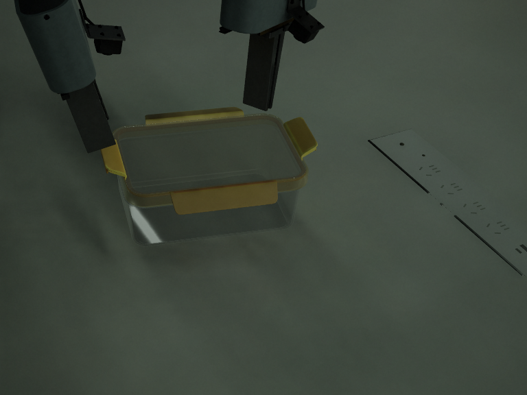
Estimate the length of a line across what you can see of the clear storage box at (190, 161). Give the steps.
Actual span ≈ 22.5 cm
Endpoints: (105, 170), (316, 150)
Span in pixels = √((316 − 105)² + (170 − 150)²) = 212 px
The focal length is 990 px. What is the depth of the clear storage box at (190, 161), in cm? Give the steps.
Distance from the camera = focal length × actual span / span in pixels = 990 × 22.5 / 212 = 105.1 cm
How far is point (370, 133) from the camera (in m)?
1.26
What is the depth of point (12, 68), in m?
1.34
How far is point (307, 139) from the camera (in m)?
1.08
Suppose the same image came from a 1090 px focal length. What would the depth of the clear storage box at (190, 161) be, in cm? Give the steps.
Distance from the camera = focal length × actual span / span in pixels = 1090 × 22.5 / 212 = 115.7 cm
